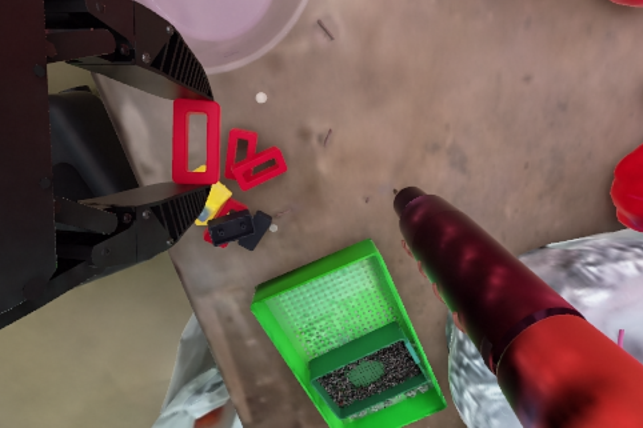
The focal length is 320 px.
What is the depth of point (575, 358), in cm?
8.3
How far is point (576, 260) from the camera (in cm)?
31.2
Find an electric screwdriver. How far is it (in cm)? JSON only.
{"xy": [555, 383], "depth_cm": 8.2}
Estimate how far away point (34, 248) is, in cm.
7.0
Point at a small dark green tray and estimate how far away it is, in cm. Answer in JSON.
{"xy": [351, 352], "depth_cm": 36.0}
